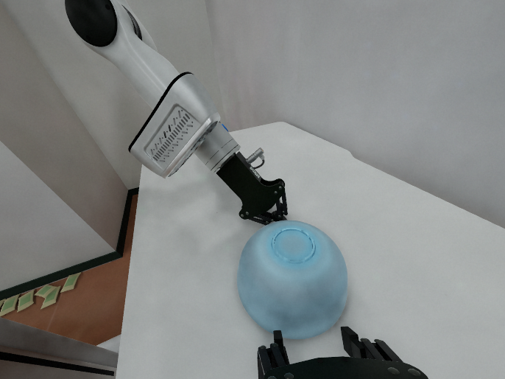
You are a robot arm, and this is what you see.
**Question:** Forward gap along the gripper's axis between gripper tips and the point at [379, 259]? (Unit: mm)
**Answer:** The point at [379, 259]: 86 millimeters.

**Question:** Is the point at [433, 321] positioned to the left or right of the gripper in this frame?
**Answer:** It's right for the point at [433, 321].

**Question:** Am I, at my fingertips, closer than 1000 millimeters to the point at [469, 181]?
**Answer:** yes

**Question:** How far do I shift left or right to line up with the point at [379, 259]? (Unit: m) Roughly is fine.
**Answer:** Roughly 0.13 meters to the right for the point at [379, 259].

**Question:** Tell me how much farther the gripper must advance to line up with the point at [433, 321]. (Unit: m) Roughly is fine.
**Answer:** 0.04 meters or so.

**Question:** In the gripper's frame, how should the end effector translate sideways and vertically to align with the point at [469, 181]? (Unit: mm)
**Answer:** To line the gripper up with the point at [469, 181] in its own frame, it should move 337 millimeters to the right and 208 millimeters up.

